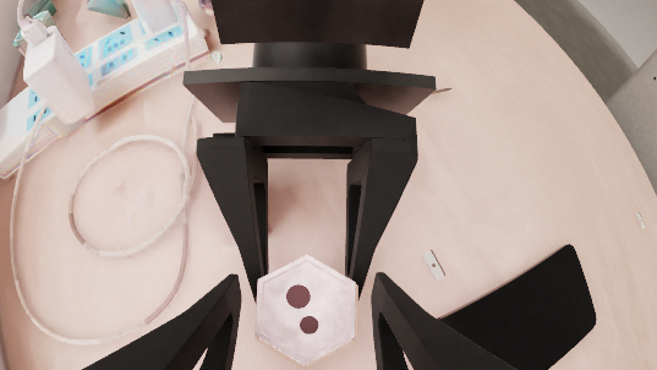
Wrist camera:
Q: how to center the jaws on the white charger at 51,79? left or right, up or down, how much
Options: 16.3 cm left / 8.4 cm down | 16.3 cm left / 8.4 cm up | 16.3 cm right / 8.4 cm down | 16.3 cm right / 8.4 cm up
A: 16.3 cm left / 8.4 cm up
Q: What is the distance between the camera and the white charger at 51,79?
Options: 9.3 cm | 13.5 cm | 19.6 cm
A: 13.5 cm
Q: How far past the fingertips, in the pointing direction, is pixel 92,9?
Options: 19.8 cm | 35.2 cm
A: 19.8 cm
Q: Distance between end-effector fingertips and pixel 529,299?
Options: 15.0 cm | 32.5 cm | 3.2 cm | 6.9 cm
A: 15.0 cm
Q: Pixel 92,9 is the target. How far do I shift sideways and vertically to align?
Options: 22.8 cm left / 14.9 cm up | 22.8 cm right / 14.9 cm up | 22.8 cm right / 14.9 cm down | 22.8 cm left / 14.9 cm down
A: 22.8 cm left / 14.9 cm up
